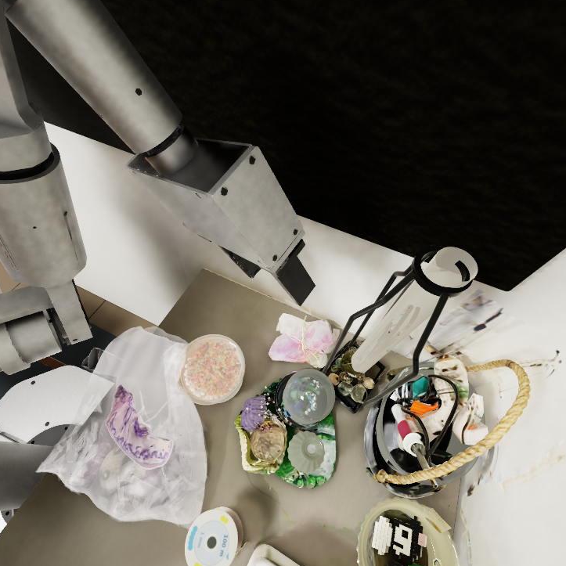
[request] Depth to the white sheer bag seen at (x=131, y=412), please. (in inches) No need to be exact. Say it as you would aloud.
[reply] Eighteen inches.
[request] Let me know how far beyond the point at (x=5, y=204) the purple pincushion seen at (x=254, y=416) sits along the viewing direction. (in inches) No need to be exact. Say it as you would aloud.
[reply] Eleven inches.
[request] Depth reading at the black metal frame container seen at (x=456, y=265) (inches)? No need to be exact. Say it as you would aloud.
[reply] Ten inches.
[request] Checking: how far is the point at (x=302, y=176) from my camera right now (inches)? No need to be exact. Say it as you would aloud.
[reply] Thirteen inches.
